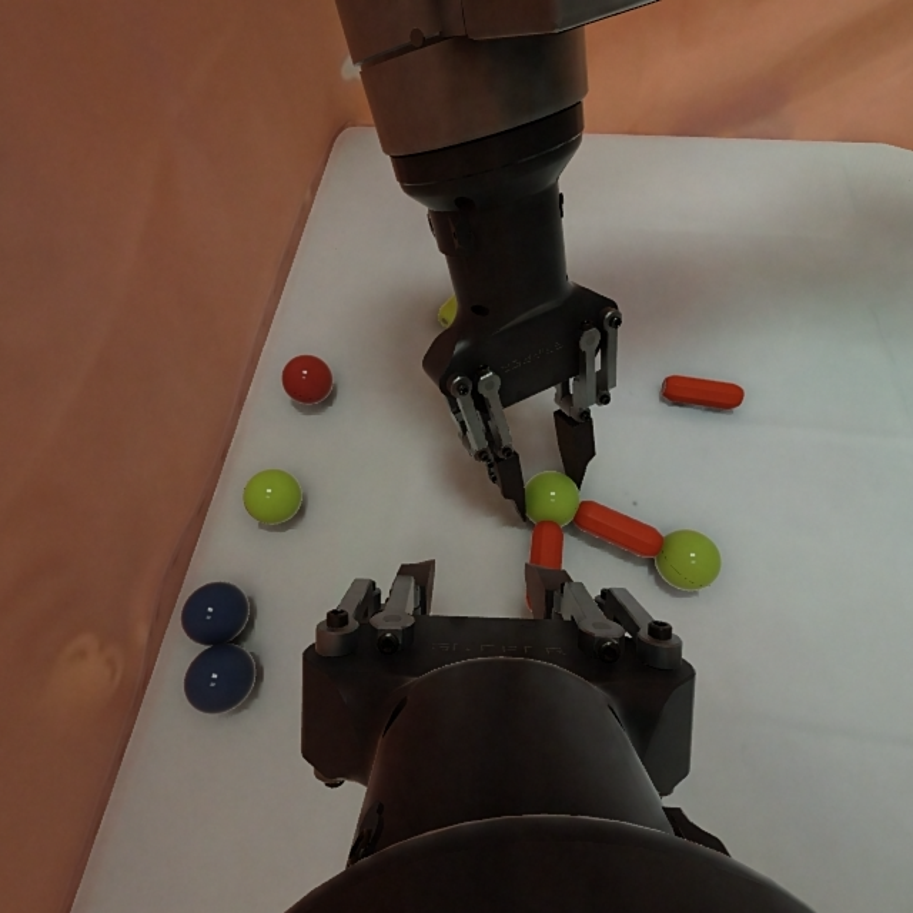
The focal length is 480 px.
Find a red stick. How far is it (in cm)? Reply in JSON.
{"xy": [616, 532], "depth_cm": 27.3}
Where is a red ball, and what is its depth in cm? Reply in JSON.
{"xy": [308, 390], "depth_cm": 32.2}
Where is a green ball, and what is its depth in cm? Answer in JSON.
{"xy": [271, 491], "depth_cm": 28.4}
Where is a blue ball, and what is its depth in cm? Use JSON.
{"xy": [230, 612], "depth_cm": 26.0}
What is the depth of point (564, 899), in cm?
3.1
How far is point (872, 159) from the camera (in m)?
0.44
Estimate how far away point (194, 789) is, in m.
0.25
